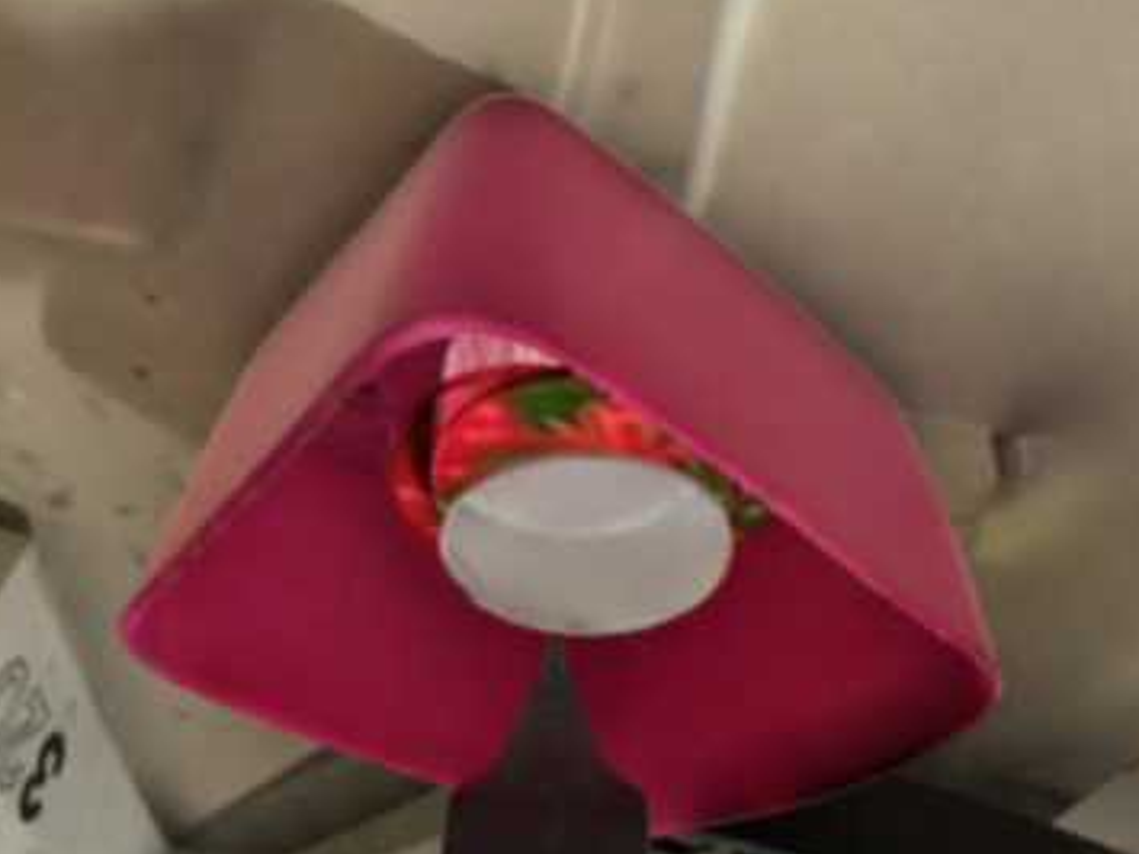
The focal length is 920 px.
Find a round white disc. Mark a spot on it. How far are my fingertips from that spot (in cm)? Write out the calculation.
Where the fingertips would meet: at (557, 631), depth: about 14.1 cm
Round white disc: at (537, 544), depth: about 16.1 cm
Forward = object depth - fingertip depth = 16.1 - 14.1 = 2.0 cm
Right of the fingertips: about -0.4 cm
Down from the fingertips: about -1.0 cm
Total distance = sqrt(forward^2 + right^2 + down^2) = sqrt(2.0^2 + (-0.4)^2 + (-1.0)^2) = 2.3 cm
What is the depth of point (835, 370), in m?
0.157
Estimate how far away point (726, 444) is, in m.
0.104
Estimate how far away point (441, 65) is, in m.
0.135
